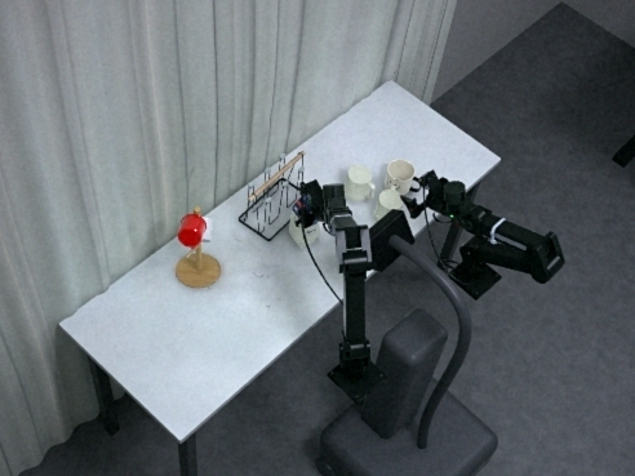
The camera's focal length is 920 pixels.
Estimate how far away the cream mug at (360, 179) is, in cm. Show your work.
True size ≈ 12.3 cm
Opposite edges: (360, 165), (360, 202)
Apparent size = 202 − 165 = 37 px
Distance = focal length × true size ÷ apparent size = 920 × 12.3 ÷ 37 = 305.8 cm
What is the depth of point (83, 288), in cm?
268.5
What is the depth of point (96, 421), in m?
3.312
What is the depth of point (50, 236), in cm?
237.1
